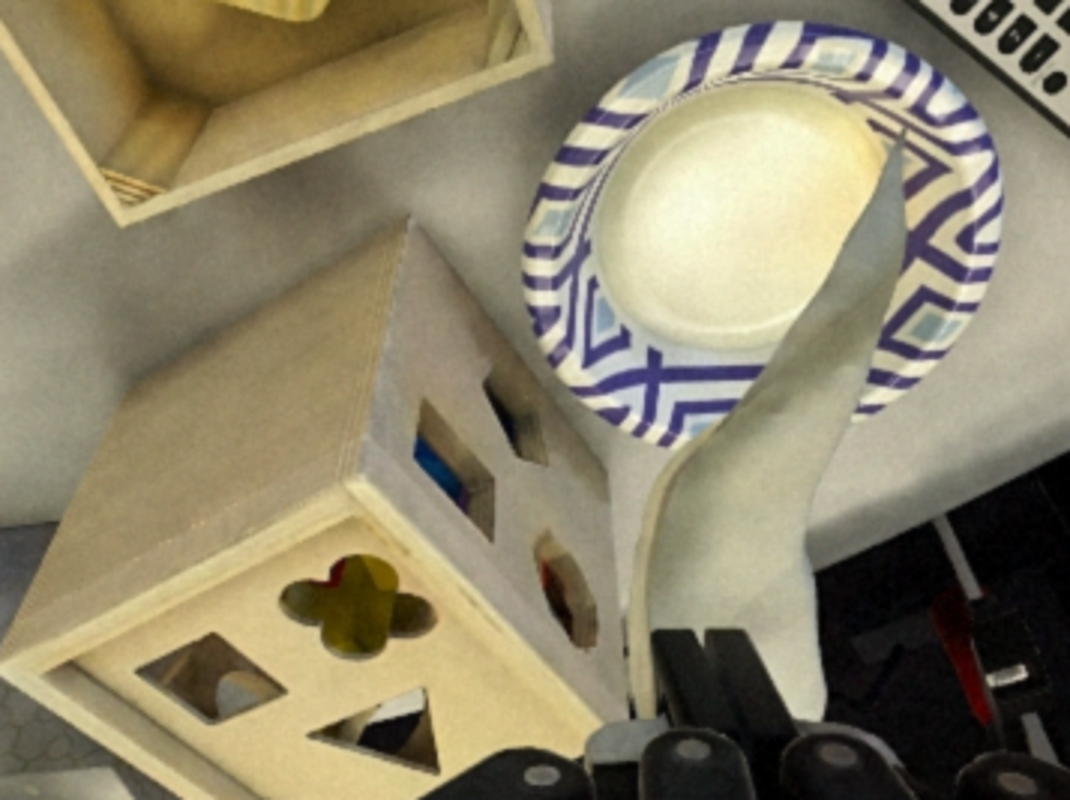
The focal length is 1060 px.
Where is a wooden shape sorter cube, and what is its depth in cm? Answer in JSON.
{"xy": [175, 474], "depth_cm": 32.7}
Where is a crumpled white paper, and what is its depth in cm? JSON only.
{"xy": [741, 474], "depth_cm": 17.1}
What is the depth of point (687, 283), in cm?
37.8
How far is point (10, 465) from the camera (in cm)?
44.2
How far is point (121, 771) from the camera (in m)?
0.363
